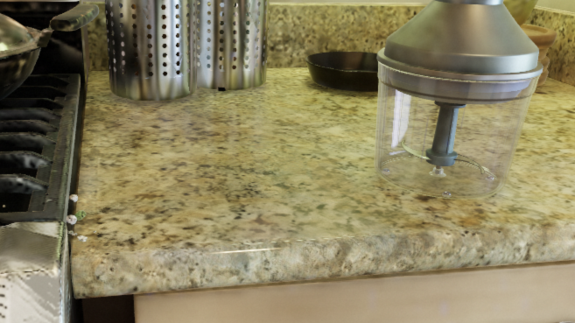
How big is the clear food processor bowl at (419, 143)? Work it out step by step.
Real span ≈ 11.9 cm
Opposite edges: (376, 127), (518, 138)
Span in the image = √((518 − 376)² + (138 − 127)²) = 142 px
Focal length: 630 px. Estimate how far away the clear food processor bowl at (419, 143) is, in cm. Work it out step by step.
Depth = focal length × real span / span in the image = 630 × 11.9 / 142 = 52.8 cm
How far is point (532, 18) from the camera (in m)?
1.06
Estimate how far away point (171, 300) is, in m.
0.48
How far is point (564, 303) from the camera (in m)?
0.56
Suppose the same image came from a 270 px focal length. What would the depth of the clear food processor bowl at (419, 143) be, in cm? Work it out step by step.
Depth = focal length × real span / span in the image = 270 × 11.9 / 142 = 22.6 cm
